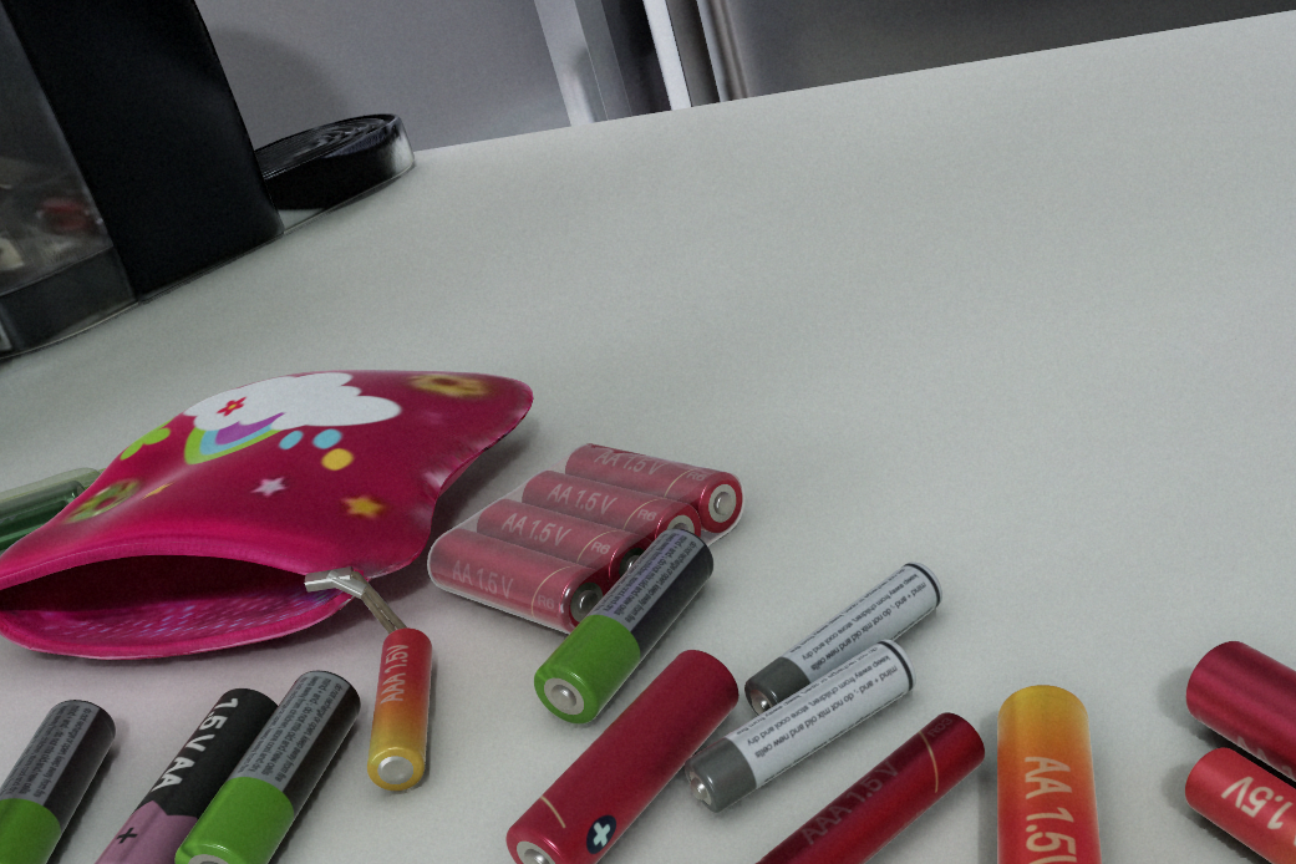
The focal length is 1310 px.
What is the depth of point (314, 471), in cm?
30.0
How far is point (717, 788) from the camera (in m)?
0.210
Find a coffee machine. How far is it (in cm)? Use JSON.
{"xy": [121, 80], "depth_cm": 59.5}
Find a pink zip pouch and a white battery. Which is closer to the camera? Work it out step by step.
Pink zip pouch: pixel (174, 549), depth ≈ 28.4 cm
White battery: pixel (854, 686), depth ≈ 22.2 cm
Compare the depths: 22.2 < 28.4
Closer to the camera: white battery
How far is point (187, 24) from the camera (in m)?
0.618
